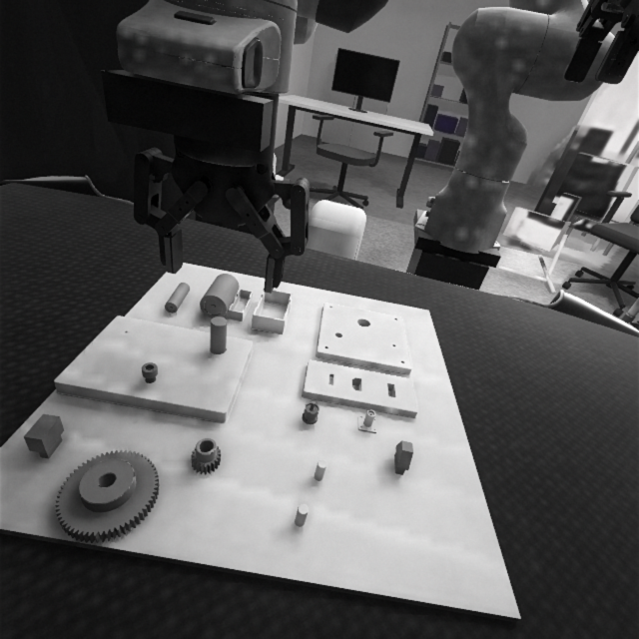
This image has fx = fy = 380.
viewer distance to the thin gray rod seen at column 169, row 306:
446 mm.
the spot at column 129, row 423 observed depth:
317 mm.
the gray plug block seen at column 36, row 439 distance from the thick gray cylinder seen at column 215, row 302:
221 mm.
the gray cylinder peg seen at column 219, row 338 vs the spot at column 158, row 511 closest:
The spot at column 158, row 511.
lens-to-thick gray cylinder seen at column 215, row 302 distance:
444 mm.
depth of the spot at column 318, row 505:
287 mm.
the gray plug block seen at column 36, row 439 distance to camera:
265 mm.
